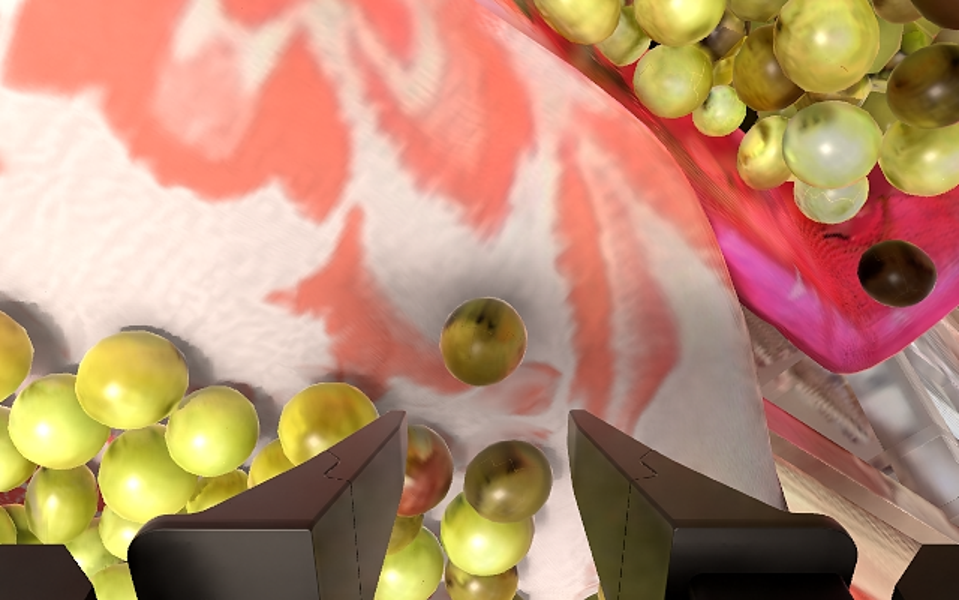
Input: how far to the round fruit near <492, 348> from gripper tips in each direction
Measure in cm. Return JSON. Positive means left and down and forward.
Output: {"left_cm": 0, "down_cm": 0, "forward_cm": 4}
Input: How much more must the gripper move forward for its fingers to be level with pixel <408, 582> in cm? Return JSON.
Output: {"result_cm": 6}
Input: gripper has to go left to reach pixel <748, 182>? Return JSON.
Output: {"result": false}
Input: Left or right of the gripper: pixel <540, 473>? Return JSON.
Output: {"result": "right"}
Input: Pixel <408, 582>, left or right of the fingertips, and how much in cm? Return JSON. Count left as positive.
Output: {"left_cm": 3}
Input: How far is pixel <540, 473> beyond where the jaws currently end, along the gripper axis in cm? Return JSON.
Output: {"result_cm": 5}
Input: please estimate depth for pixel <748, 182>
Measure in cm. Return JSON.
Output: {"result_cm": 32}
